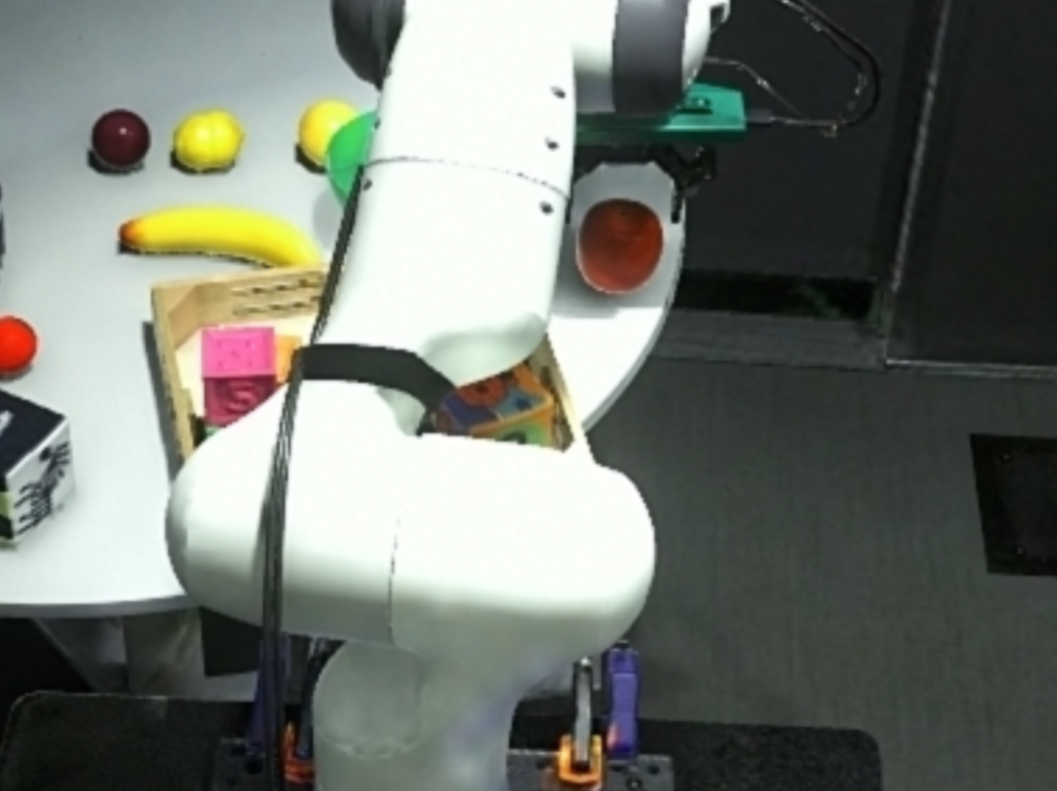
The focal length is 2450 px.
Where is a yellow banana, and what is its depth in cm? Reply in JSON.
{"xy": [236, 227], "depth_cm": 203.7}
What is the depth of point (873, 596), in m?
2.827
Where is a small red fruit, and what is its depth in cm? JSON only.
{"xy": [4, 353], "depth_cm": 190.7}
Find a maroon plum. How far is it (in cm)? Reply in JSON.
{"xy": [127, 135], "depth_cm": 210.5}
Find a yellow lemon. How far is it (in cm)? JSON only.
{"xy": [199, 135], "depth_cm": 211.5}
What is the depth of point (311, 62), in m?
2.277
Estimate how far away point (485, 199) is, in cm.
126.1
